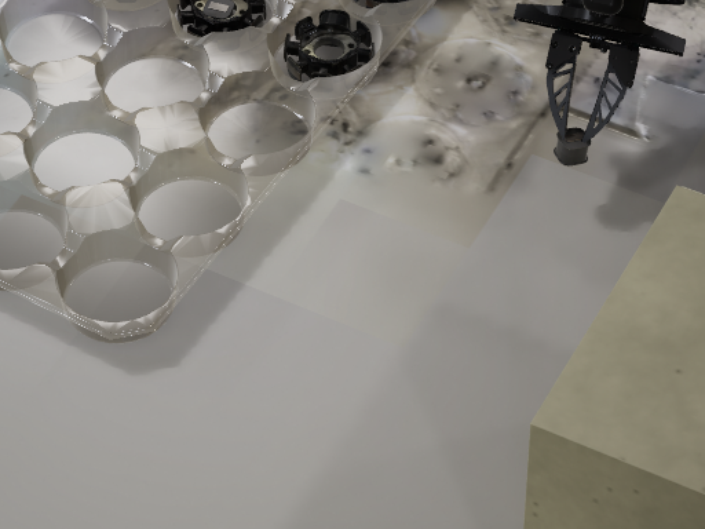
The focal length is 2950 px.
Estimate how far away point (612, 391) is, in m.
2.156
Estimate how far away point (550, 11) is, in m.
2.558
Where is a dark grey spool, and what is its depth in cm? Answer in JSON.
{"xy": [576, 152], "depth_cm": 256.0}
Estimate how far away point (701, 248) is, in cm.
224.7
